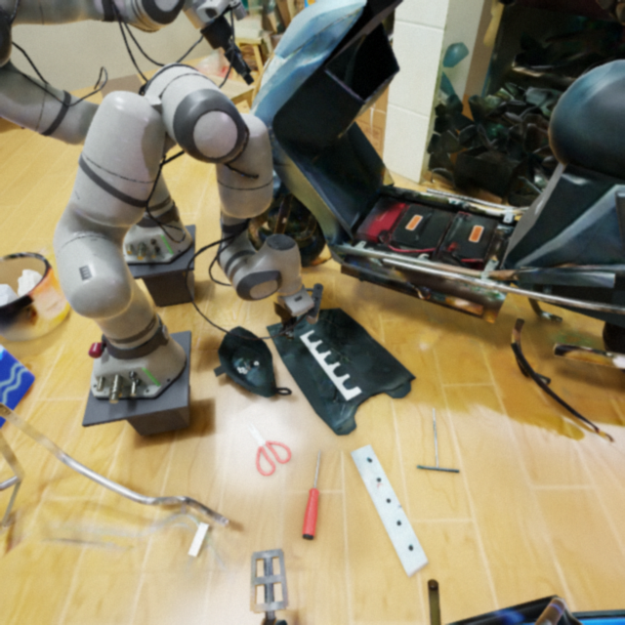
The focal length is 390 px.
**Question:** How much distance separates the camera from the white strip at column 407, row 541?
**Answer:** about 0.874 m

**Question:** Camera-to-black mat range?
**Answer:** about 1.238 m

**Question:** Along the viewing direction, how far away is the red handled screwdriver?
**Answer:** about 0.928 m

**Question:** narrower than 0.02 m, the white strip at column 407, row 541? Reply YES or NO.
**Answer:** NO

